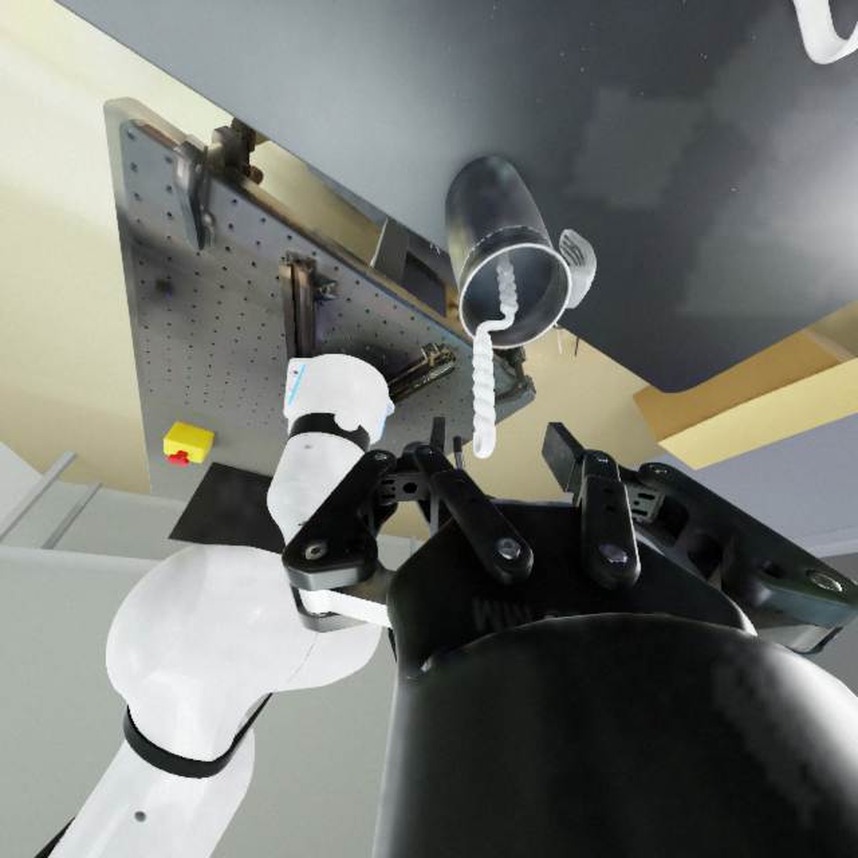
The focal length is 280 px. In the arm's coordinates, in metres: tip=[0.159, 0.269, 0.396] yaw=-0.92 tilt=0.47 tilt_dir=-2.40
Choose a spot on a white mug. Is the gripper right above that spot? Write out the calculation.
White mug: pixel (823, 31)
Going straight down, the gripper lands at: (461, 224)
Offset right in the image ≈ 0.264 m
Offset up in the image ≈ 0.141 m
Image right, in the arm's axes = (cos(yaw), sin(yaw)) = (cos(-0.92), sin(-0.92)) = (0.606, -0.796)
Image up, in the arm's axes = (-sin(yaw), cos(yaw)) = (0.796, 0.606)
Move = offset right × image right + offset up × image up = 0.264 × (0.606, -0.796) + 0.141 × (0.796, 0.606) = (0.272, -0.125) m
Goal = tip + move = (0.159, 0.269) + (0.272, -0.125) = (0.431, 0.144) m
Distance to move = √(0.272² + (-0.125)²) = 0.299 m
Lined up (within 0.02 m)? 0.299 ≥ 0.02, so no
